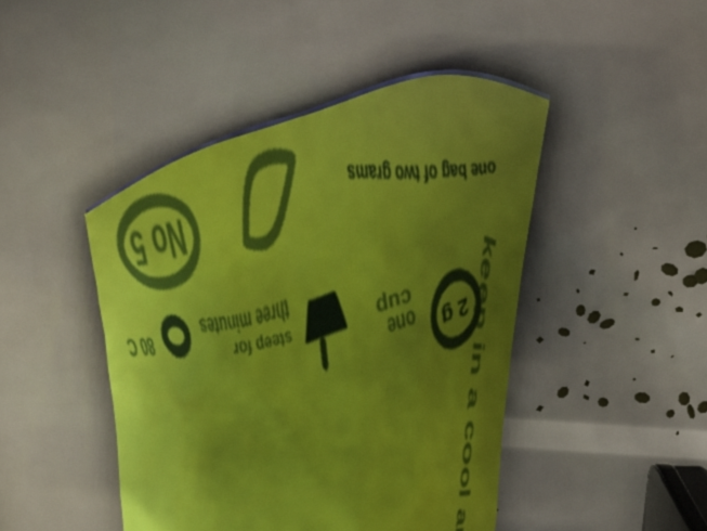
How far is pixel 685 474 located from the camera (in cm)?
9.3

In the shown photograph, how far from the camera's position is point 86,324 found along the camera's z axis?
12.0 cm

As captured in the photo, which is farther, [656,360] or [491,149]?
[656,360]

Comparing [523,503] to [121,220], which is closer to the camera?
[121,220]

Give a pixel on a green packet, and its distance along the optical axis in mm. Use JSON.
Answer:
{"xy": [252, 434], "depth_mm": 105}

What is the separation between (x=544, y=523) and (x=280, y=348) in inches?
2.27

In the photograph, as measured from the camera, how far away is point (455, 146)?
0.331ft

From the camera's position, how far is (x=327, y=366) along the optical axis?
0.340 feet

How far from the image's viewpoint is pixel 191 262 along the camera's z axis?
10.7 cm

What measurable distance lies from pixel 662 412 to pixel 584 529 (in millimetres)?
24

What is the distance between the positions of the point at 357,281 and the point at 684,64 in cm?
5.1

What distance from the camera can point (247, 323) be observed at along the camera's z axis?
0.105 meters

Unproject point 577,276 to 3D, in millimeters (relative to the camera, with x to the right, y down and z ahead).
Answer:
(32, 2, 117)

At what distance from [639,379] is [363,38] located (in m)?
0.064

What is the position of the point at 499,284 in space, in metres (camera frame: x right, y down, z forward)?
(0.018, 0.002, 0.102)

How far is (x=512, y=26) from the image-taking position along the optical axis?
10.4 centimetres

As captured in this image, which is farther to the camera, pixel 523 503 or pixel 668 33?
pixel 523 503

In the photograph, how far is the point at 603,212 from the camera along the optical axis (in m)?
0.113
